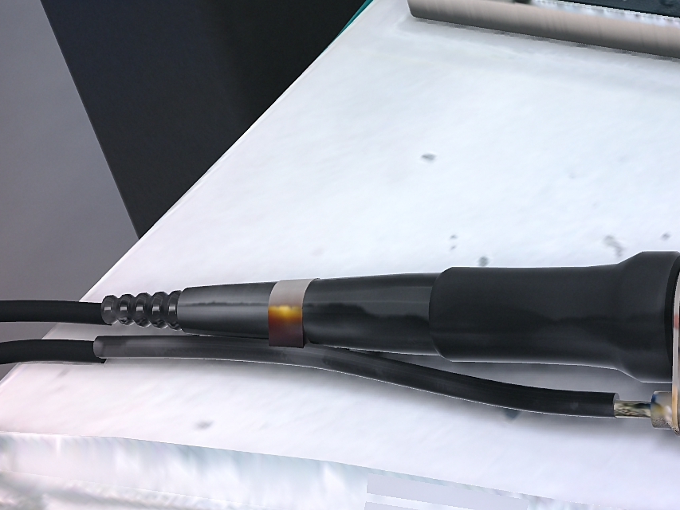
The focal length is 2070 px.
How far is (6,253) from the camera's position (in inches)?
69.81

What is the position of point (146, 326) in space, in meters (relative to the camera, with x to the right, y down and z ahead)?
(-0.038, 0.014, 0.404)

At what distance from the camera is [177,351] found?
1.298 ft

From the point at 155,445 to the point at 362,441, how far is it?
0.122 feet

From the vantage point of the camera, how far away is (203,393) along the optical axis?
15.45 inches

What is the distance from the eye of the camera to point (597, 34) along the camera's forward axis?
44.1 cm

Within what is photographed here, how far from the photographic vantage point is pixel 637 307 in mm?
349

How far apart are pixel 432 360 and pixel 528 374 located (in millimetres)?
19

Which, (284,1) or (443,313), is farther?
(284,1)

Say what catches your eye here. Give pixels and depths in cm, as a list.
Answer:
- black cables (1, 307): 41.6 cm
- black soldering iron (492, 311): 36.4 cm

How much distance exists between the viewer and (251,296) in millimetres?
389

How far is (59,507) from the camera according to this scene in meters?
0.379

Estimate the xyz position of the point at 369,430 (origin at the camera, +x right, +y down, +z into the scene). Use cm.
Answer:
(0.5, 3.2, 37.4)

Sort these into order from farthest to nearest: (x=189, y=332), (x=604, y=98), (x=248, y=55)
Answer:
(x=248, y=55)
(x=604, y=98)
(x=189, y=332)

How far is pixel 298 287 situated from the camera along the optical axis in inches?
15.17

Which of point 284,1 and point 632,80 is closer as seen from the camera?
point 632,80

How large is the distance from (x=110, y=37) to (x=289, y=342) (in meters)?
0.681

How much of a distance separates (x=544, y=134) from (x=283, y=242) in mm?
58
